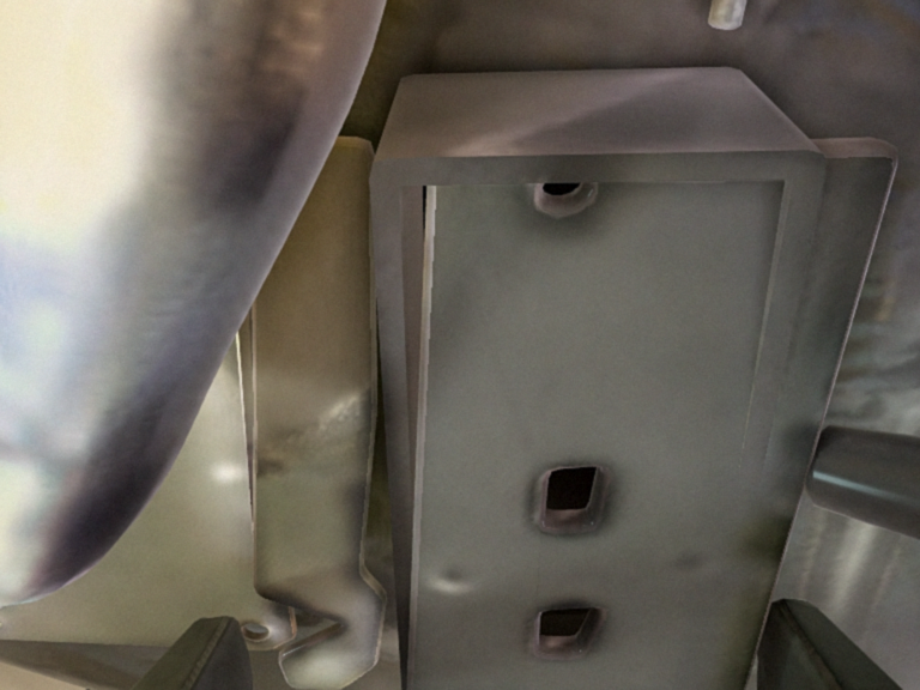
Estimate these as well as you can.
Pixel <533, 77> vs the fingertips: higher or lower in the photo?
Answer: higher
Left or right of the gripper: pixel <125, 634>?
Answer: left
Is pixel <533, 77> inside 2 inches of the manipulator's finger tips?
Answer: no
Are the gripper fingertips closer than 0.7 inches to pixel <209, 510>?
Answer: no
